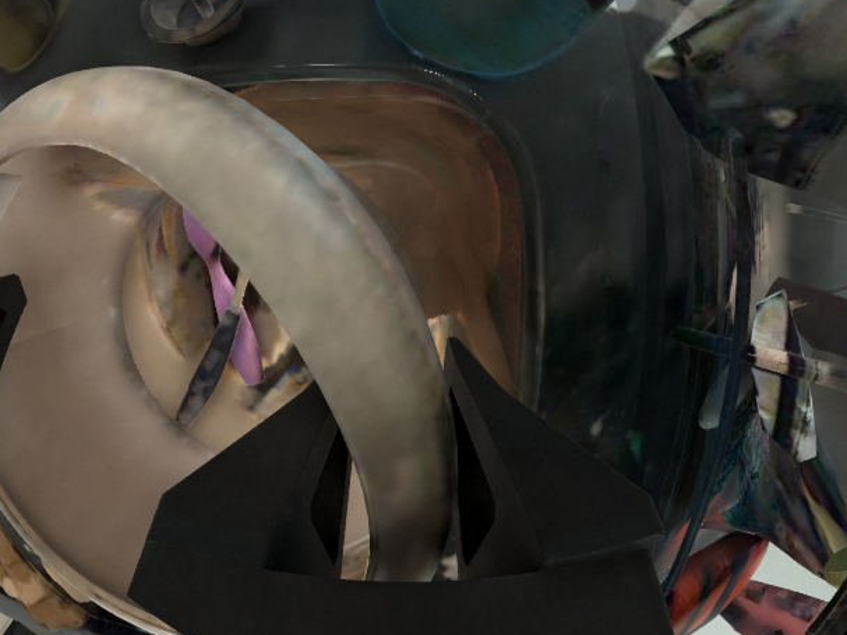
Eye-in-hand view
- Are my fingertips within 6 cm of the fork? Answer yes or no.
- No.
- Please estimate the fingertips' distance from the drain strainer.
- Roughly 22.1 cm.
